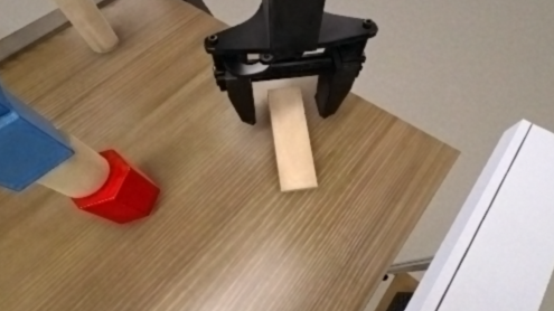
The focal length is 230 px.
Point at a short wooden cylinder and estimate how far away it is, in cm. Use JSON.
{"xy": [76, 182], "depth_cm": 13.0}
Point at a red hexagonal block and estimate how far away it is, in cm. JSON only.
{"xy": [125, 198], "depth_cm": 15.1}
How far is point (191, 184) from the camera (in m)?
0.189
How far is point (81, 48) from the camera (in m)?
0.258
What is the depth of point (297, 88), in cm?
20.1
